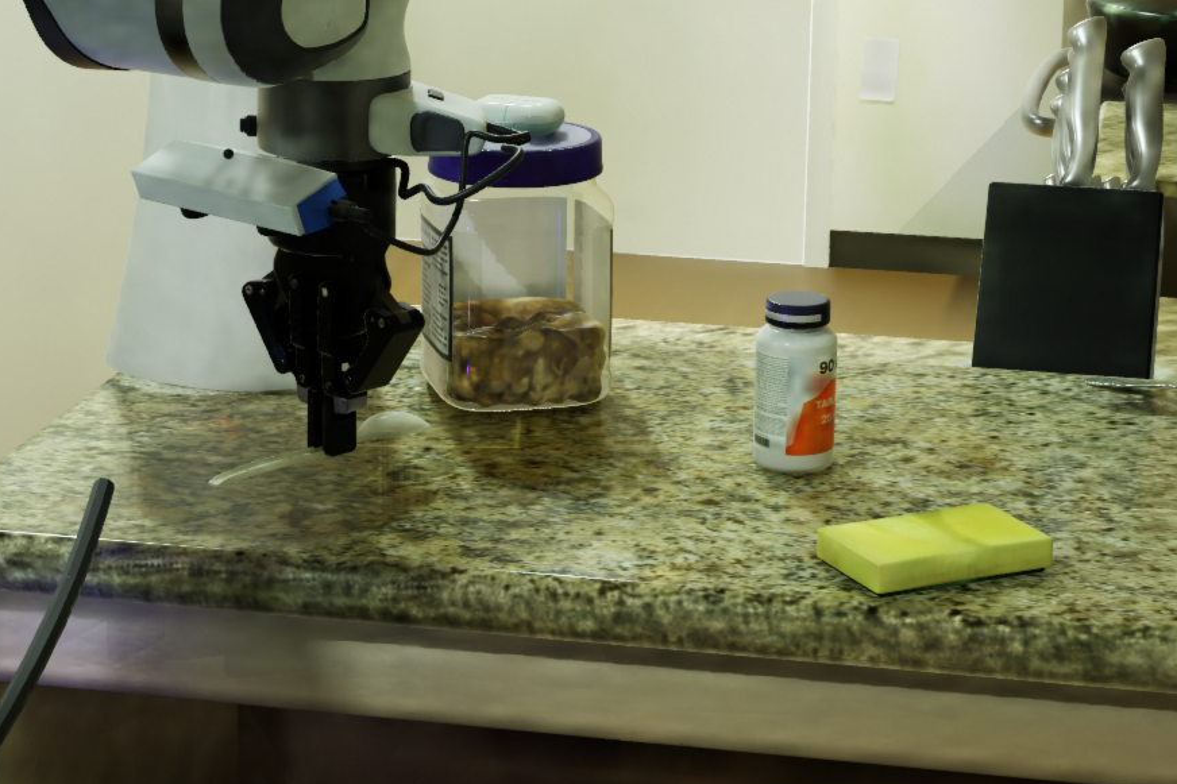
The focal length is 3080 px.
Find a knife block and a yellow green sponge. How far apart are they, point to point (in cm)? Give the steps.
Knife block: at (1098, 261), depth: about 219.5 cm
Yellow green sponge: at (926, 562), depth: about 168.6 cm
Gap in the image plane: about 24.6 cm
Depth gap = 219.5 - 168.6 = 50.9 cm
Straight-line distance = sqrt(gap in the image plane^2 + depth gap^2) = sqrt(24.6^2 + 50.9^2) = 56.5 cm
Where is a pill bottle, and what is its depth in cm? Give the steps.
Position in the image: (791, 431)
Edges: (792, 473), (797, 329)
Size in the image = sqrt((797 - 792)^2 + (473 - 329)^2) = 144 px
Physical size: about 9.0 cm
Depth = focal length * physical size / size in the image = 3080 * 9.0 / 144 = 192.5 cm
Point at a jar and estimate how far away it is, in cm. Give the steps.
Position in the image: (509, 336)
Edges: (515, 410), (518, 187)
Size in the image = sqrt((518 - 515)^2 + (410 - 187)^2) = 223 px
Physical size: about 14.6 cm
Depth = focal length * physical size / size in the image = 3080 * 14.6 / 223 = 201.7 cm
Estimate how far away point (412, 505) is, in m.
1.823
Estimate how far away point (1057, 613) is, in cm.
166.4
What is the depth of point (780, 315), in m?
1.869
